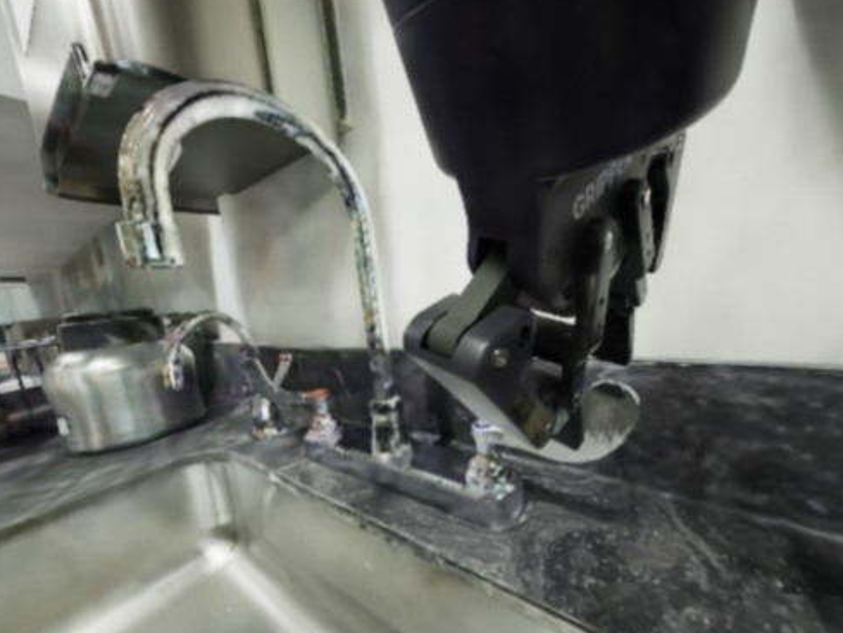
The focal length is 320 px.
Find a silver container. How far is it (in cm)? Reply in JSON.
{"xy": [107, 407], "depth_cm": 40.2}
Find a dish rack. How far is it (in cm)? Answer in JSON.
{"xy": [19, 407], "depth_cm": 48.9}
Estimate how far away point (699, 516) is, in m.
0.214
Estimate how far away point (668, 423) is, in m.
0.221
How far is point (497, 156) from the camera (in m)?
0.066
